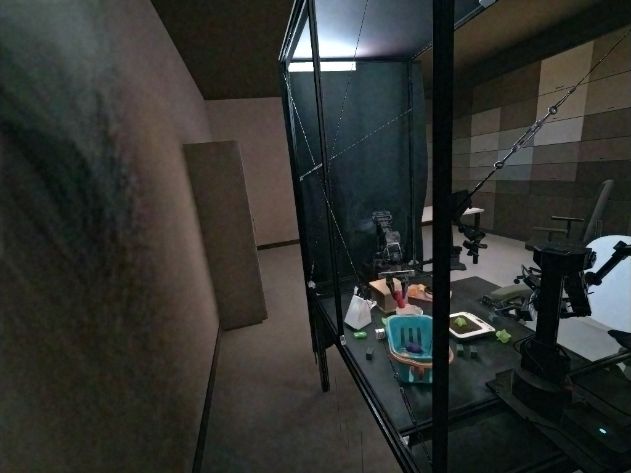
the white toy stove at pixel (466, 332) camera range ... 1.04 m.
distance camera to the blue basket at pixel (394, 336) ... 1.03 m.
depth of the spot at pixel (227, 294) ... 2.55 m.
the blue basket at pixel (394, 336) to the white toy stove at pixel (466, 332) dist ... 0.29 m.
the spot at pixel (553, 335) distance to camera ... 0.68 m.
